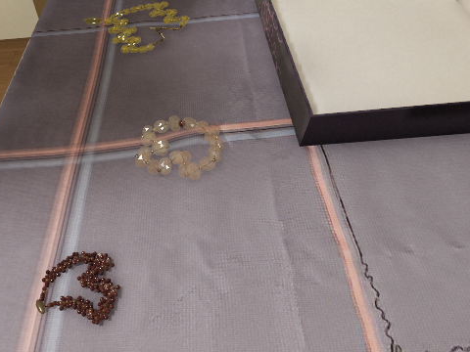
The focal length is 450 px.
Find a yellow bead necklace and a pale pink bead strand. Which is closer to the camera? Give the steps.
Yellow bead necklace: pixel (168, 12), depth ≈ 46.8 cm
Pale pink bead strand: pixel (140, 159), depth ≈ 31.2 cm
Compare the depths: 31.2 < 46.8
Answer: pale pink bead strand
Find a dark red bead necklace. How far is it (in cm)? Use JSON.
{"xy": [105, 259], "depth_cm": 26.4}
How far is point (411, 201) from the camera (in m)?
0.277
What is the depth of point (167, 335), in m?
0.232
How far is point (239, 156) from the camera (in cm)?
31.8
